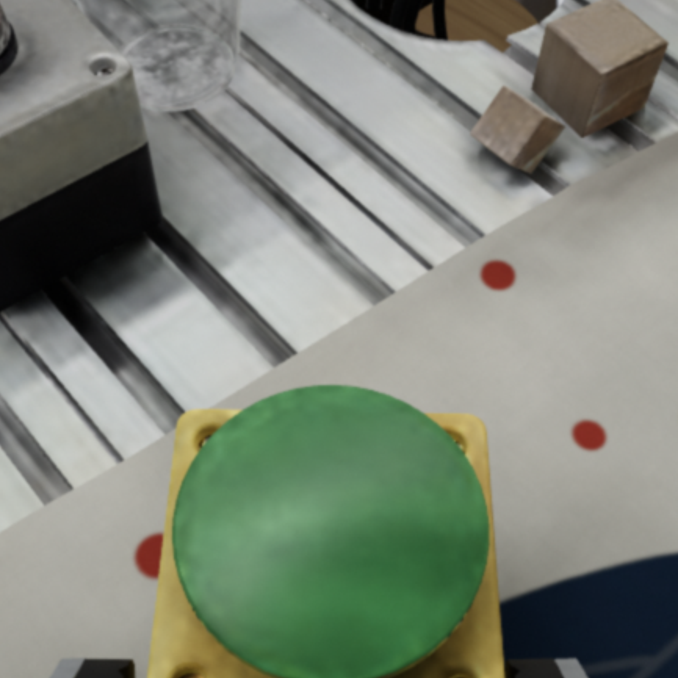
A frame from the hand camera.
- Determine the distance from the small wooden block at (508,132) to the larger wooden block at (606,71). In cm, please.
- 3.9 cm.
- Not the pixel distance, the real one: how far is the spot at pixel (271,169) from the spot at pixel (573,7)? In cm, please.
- 15.9 cm.
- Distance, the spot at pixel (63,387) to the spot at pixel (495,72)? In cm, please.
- 20.4 cm.
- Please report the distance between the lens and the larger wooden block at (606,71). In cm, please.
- 33.1 cm.
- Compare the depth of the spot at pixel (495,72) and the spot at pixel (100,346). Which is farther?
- The spot at pixel (495,72).
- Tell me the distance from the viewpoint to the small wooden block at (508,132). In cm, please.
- 33.5 cm.
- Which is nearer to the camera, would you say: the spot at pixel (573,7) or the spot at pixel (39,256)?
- The spot at pixel (39,256).
